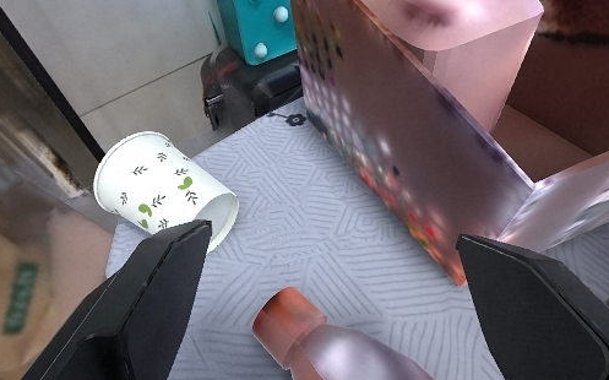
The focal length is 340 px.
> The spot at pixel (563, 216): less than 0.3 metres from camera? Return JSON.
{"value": true}
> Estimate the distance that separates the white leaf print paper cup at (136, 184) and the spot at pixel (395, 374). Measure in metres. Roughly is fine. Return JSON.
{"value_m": 0.19}
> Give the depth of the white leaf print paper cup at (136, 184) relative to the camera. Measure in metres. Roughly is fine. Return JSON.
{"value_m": 0.22}
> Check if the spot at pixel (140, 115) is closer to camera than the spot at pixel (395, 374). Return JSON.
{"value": false}
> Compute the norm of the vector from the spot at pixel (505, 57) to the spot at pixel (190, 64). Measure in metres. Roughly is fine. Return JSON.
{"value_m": 0.77}
